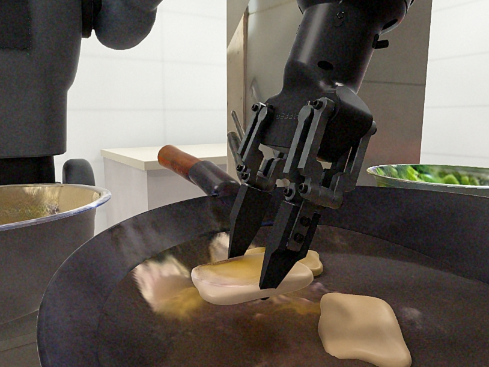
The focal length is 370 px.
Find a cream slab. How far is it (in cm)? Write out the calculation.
Location: (375, 335)
Opposite edges: (318, 325), (401, 334)
Apparent size = sqrt((401 - 318)^2 + (334 - 325)^2) = 83 px
True size: about 4.9 cm
Distance from the camera = focal length * true size / apparent size = 370 * 4.9 / 83 = 21.8 cm
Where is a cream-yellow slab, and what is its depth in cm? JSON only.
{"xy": [233, 272], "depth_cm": 23.5}
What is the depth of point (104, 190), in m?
0.493
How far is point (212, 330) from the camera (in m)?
0.242
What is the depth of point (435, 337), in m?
0.232
